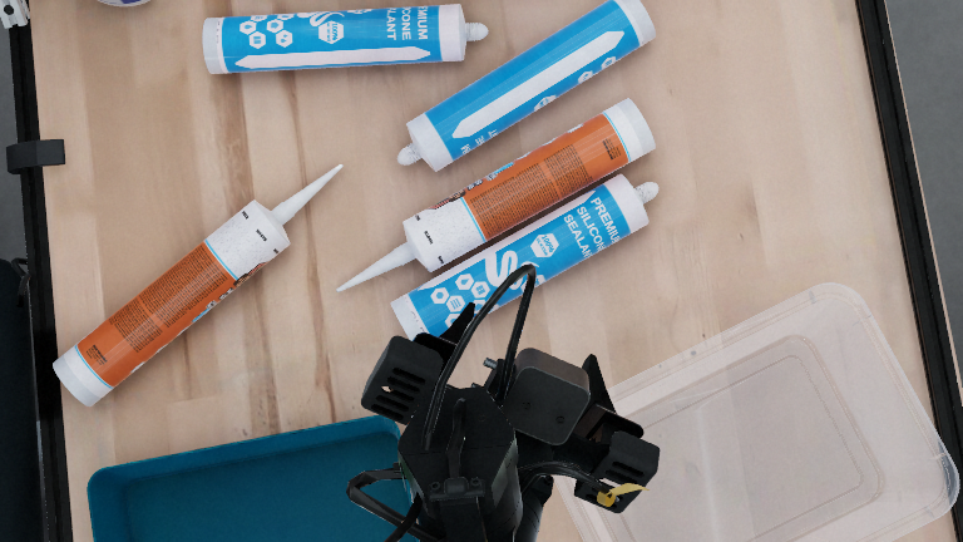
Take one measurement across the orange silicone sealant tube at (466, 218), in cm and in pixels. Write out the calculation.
Actual size ≈ 29.2 cm
Edge pixels: (336, 291), (645, 120)
Size in the image = √((645 - 336)² + (291 - 120)²) = 353 px
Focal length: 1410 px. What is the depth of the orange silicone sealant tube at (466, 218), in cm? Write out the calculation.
Depth = focal length × actual size / size in the image = 1410 × 29.2 / 353 = 116.6 cm
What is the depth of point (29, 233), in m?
1.225
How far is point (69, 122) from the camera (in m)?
1.240
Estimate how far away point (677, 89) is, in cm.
120.7
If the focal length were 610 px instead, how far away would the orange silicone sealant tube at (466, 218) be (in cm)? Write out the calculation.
Depth = focal length × actual size / size in the image = 610 × 29.2 / 353 = 50.5 cm
